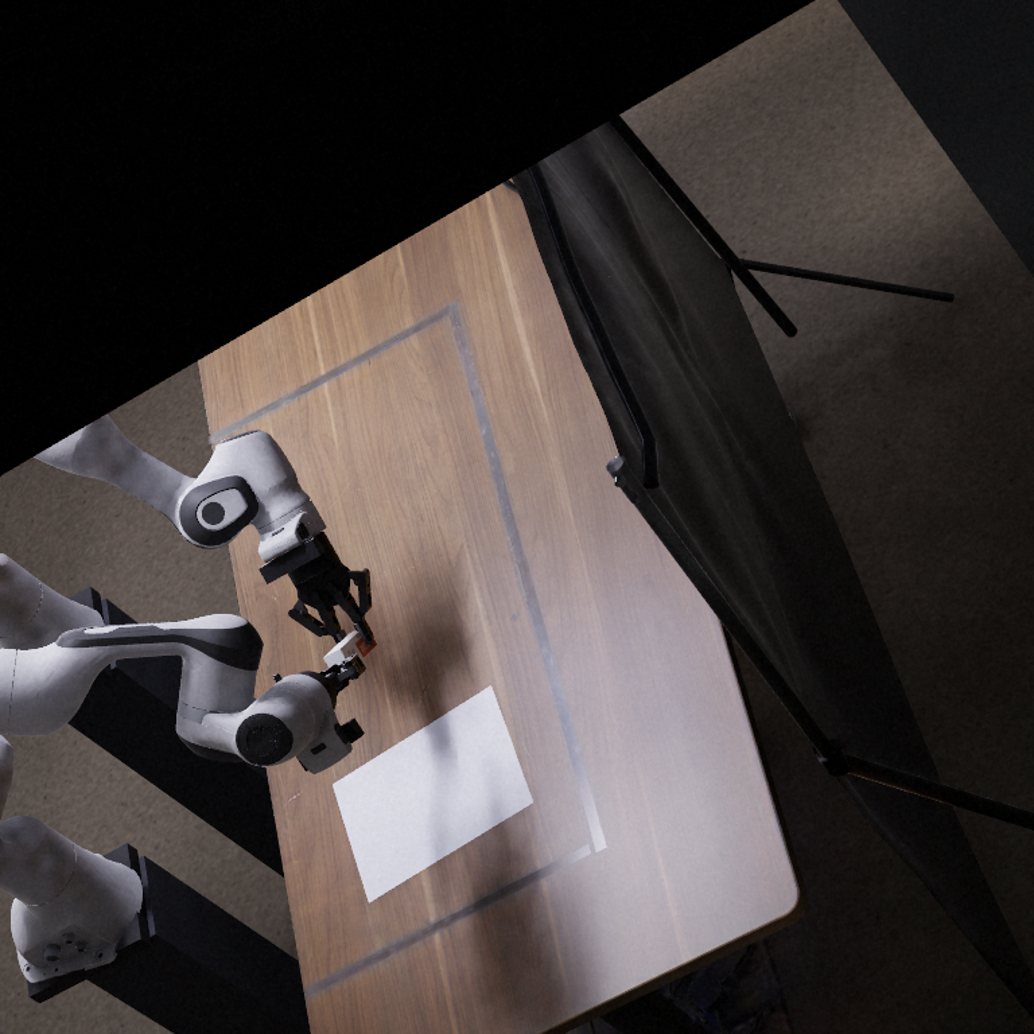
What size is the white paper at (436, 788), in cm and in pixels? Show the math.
Actual span ≈ 27.9 cm
Edges: (350, 842), (512, 743)
Apparent span = √((512 − 350)² + (842 − 743)²) = 190 px
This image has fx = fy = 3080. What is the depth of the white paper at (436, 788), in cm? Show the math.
Depth = focal length × actual span ÷ apparent span = 3080 × 27.9 ÷ 190 = 452.3 cm
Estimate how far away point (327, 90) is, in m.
2.617
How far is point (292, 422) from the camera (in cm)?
485.6
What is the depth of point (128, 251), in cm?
264.9
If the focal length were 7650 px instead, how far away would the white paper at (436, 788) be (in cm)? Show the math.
Depth = focal length × actual span ÷ apparent span = 7650 × 27.9 ÷ 190 = 1123.3 cm
